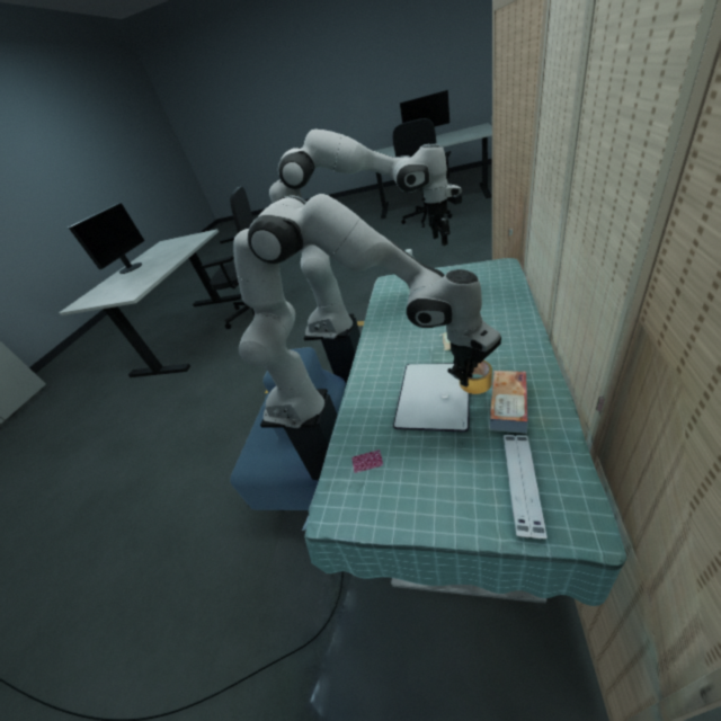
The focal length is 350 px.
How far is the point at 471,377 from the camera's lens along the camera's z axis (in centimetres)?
100.6

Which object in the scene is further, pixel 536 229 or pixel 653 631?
pixel 536 229

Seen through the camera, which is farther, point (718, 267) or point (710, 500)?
point (710, 500)

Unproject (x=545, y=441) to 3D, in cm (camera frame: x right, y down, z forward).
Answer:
(49.6, 21.5, 94.4)

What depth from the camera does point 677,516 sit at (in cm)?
56.6

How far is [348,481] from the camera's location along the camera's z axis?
0.987 meters

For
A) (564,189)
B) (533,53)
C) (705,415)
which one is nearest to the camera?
(705,415)

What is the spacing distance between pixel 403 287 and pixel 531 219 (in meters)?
0.620

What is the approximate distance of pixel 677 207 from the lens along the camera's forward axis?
1.729 ft

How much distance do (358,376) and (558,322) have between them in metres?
0.710

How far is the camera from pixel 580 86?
0.844 meters

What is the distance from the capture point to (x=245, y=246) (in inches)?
32.77

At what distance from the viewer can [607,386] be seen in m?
0.811

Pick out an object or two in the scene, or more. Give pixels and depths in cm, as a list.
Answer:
- long white bar [517, 474]: 87.1 cm
- white rectangular board [417, 380]: 122.7 cm

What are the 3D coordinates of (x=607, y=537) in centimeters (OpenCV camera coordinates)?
(51.9, 37.2, 74.1)

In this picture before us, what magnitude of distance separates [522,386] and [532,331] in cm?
34.6

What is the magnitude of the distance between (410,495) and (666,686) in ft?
1.882

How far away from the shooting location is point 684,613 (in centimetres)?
57.7
